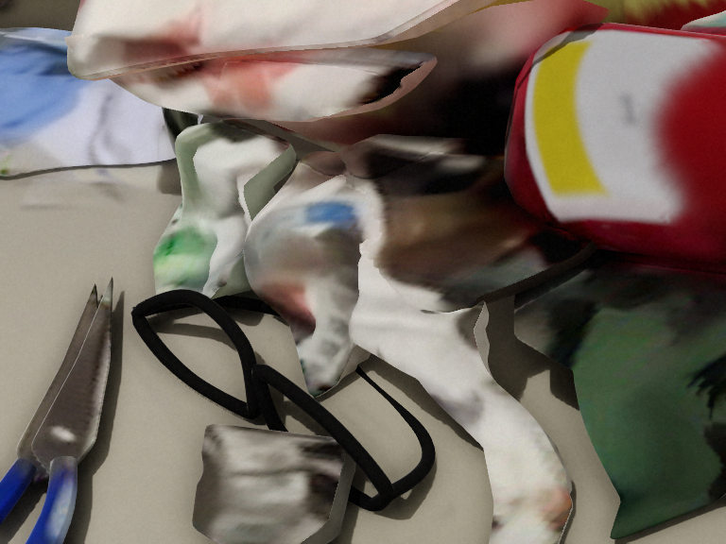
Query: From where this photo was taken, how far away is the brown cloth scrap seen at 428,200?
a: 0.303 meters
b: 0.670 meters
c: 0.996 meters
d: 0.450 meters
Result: d: 0.450 meters
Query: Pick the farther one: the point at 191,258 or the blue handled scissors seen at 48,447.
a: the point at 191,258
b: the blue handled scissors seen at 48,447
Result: a: the point at 191,258
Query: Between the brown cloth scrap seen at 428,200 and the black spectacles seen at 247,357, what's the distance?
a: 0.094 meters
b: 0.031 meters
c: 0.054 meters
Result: a: 0.094 meters
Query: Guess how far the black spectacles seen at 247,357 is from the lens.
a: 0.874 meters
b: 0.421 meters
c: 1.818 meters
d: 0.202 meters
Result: b: 0.421 meters
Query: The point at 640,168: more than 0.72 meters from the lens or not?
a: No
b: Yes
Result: a: No
